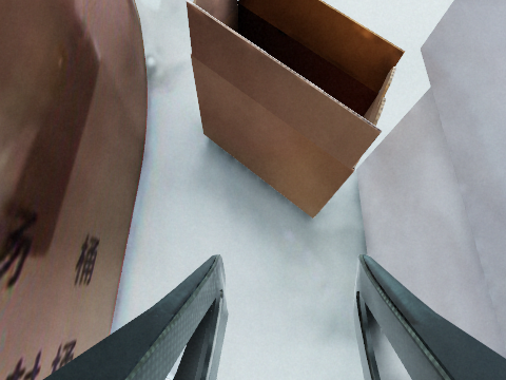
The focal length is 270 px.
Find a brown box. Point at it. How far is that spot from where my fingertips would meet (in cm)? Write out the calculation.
Where the fingertips would meet: at (287, 270), depth ≈ 9.8 cm
Brown box: at (261, 56), depth ≈ 22.4 cm
Forward = object depth − fingertip depth = 22.4 − 9.8 = 12.6 cm
Right of the fingertips ≈ -1.5 cm
Down from the fingertips ≈ -14.0 cm
Total distance = √(forward² + right² + down²) = √(12.6² + (-1.5)² + (-14.0)²) = 18.9 cm
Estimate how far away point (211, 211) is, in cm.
39.0
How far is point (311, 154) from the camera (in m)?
0.272
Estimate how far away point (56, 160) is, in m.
0.189
